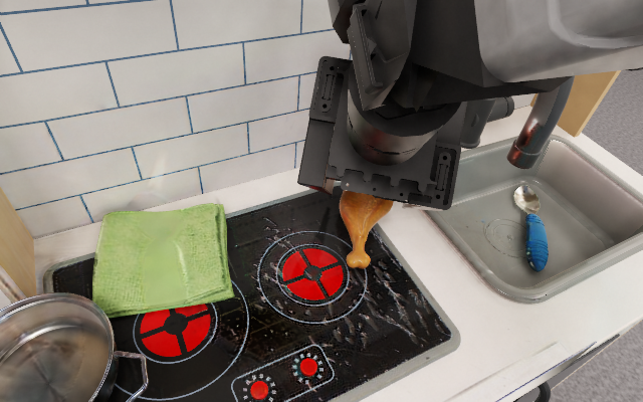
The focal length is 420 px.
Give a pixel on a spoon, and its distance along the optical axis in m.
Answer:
[533,238], 0.471 m

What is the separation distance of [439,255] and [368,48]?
0.881ft

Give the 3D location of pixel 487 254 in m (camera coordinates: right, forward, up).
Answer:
(0.185, 0.471, -0.060)

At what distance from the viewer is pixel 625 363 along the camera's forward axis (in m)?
1.023

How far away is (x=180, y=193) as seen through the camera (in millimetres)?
402

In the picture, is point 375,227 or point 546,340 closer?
point 546,340

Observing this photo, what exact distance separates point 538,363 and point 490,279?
2.87 inches

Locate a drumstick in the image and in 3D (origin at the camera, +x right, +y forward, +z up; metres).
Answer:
(359, 221), at (0.033, 0.368, -0.018)

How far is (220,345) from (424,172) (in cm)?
19.3

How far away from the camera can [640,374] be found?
100.6 centimetres

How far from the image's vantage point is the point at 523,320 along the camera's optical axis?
1.142 feet

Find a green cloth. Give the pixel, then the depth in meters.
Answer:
[165, 263], 0.341 meters

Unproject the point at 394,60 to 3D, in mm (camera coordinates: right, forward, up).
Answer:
(25, 147, 49)

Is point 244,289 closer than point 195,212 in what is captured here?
Yes

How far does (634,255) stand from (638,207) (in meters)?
0.081

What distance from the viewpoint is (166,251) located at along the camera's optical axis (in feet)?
1.145

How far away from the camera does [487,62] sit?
4.51 inches

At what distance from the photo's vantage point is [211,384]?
0.946 feet

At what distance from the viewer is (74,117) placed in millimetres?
307

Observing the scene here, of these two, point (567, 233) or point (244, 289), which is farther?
point (567, 233)
